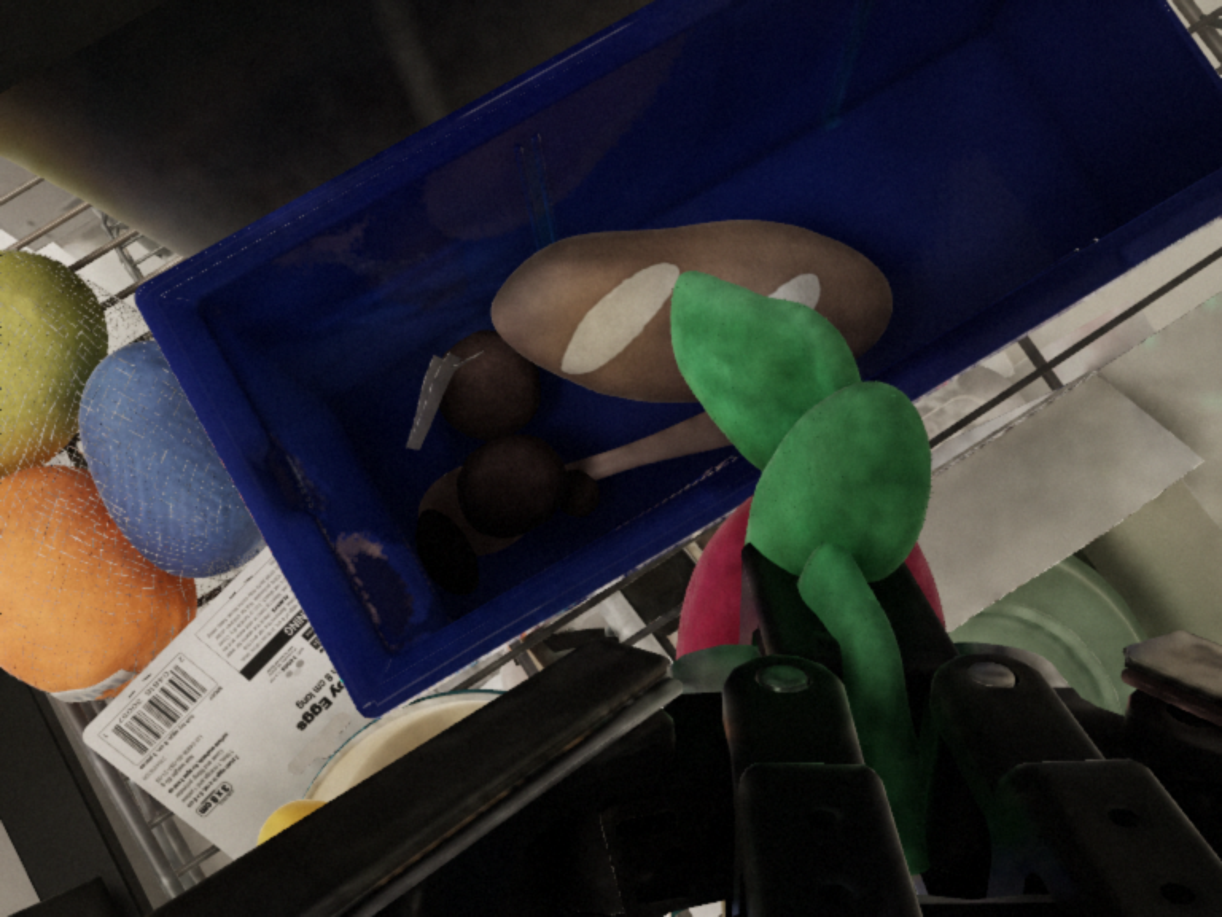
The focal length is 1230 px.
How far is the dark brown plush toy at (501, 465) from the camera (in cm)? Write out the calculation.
Real span: about 6.7 cm
Edge pixels: (444, 353), (534, 528)
Span in pixels = sqrt((534 - 444)^2 + (528 - 353)^2) = 197 px
Distance from the camera = focal length * real span / span in pixels = 1230 * 6.7 / 197 = 41.8 cm
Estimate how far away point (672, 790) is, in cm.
11.9
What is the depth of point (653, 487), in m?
0.455
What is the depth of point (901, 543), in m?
0.147
